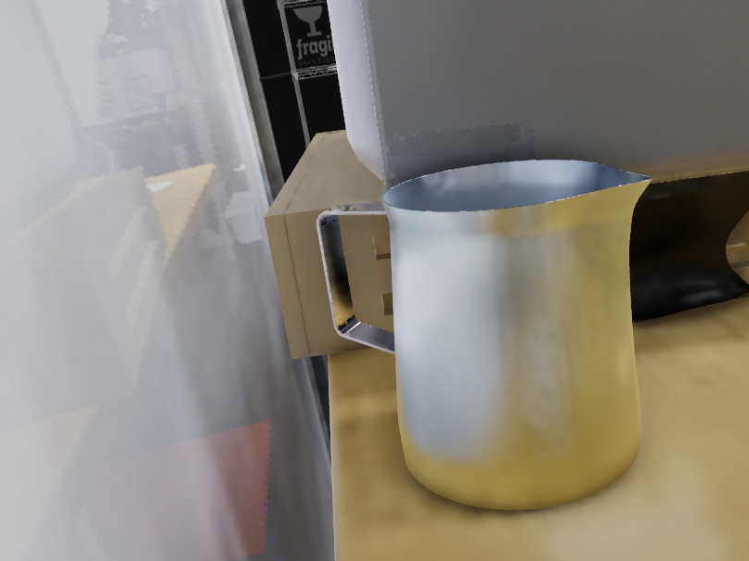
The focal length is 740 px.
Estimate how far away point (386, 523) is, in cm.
21.0
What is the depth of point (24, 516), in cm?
13.1
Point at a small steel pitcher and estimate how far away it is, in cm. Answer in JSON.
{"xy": [509, 242], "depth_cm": 18.6}
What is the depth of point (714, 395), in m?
0.26
